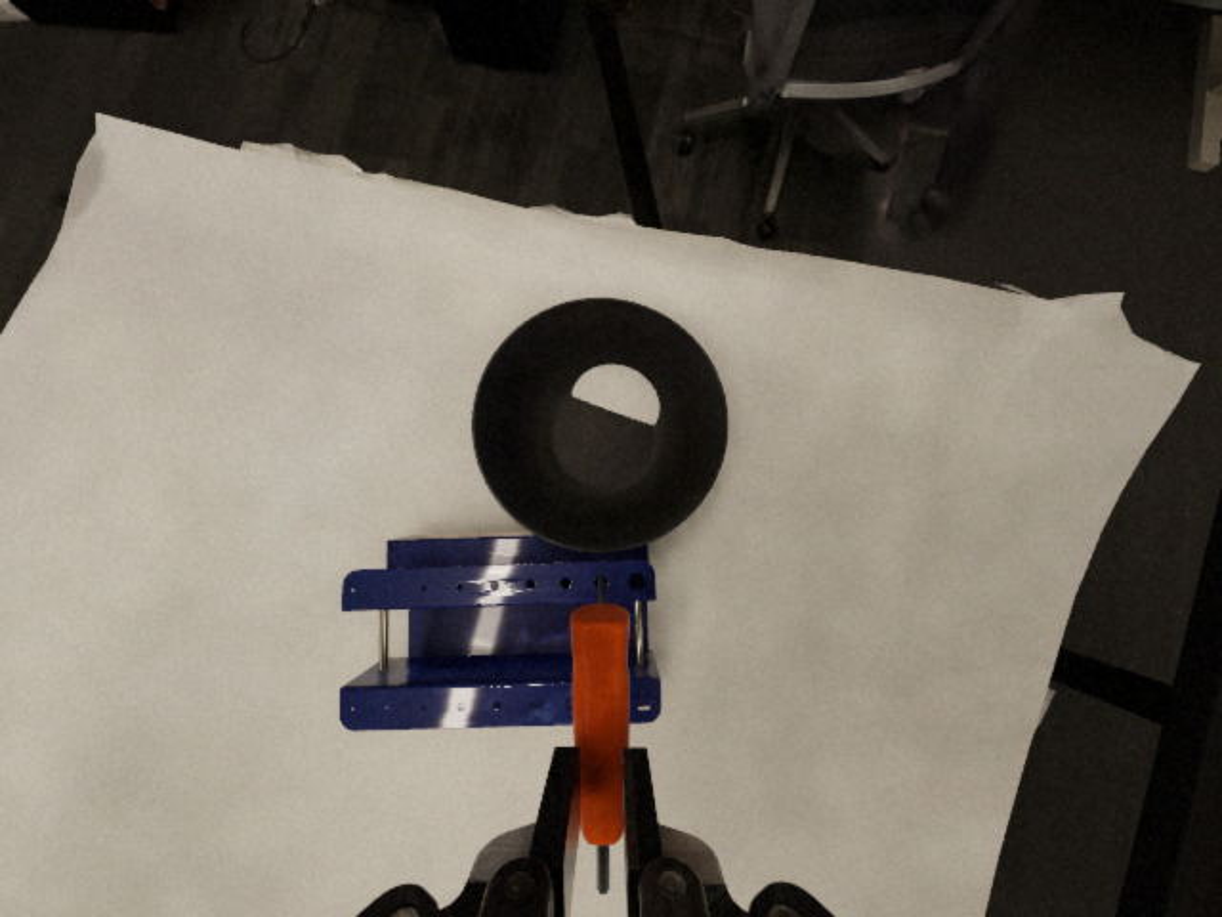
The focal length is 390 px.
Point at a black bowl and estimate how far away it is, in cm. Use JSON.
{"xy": [625, 467], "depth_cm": 32.1}
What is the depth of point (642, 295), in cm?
31.6
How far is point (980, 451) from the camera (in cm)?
30.1
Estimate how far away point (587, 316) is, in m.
0.284
